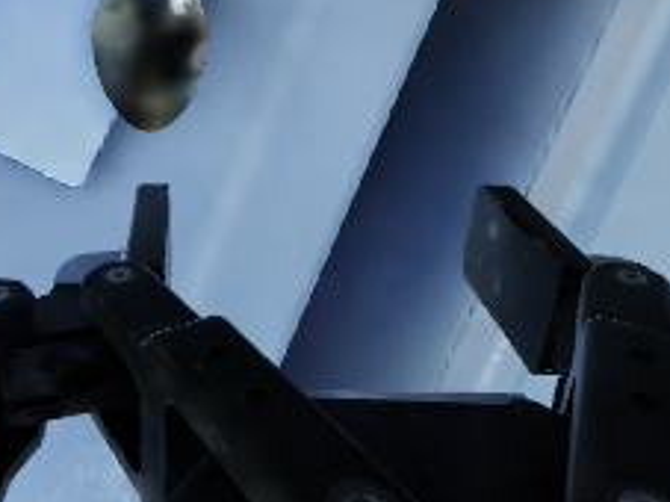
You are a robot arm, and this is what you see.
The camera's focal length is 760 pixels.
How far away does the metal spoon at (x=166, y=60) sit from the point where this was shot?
0.233 meters
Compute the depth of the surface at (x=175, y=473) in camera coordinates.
0.101 meters
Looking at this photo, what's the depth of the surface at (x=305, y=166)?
0.261 meters
